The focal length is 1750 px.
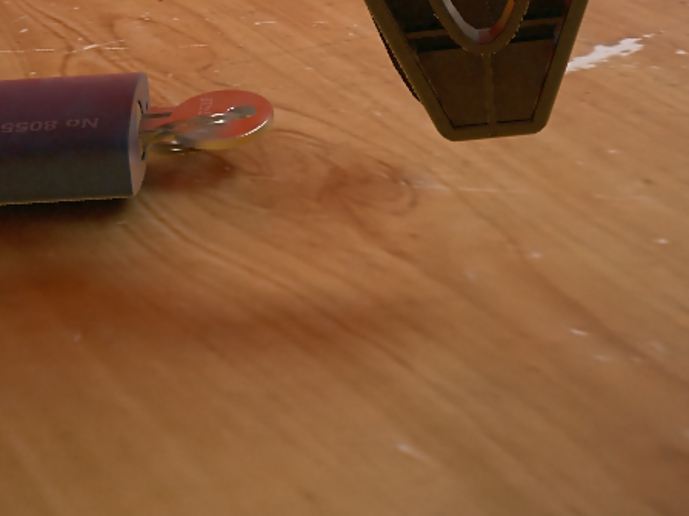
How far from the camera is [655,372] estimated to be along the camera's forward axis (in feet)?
0.728

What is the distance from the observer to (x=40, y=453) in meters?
0.211

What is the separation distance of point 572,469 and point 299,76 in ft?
0.497

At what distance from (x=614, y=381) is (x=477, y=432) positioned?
0.82 inches

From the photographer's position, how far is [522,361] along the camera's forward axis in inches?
8.90

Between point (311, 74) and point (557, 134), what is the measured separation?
5.8 cm

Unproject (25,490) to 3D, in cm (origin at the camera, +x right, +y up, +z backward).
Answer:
(-3.7, -2.7, -20.4)

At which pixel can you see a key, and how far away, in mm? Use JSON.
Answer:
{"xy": [203, 112], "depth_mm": 289}

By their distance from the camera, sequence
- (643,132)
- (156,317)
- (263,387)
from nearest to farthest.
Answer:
(263,387)
(156,317)
(643,132)

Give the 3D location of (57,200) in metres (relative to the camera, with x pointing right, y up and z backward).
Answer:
(-0.045, 0.009, -0.274)

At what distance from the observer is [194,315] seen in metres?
0.243

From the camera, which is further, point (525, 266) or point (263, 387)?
point (525, 266)

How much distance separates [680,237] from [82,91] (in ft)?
0.324

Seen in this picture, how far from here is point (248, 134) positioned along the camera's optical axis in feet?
0.924

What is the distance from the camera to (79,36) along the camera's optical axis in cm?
37.0

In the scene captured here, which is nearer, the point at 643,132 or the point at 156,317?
the point at 156,317

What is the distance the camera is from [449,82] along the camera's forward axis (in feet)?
0.767

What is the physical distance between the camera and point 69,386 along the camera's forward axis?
0.743ft
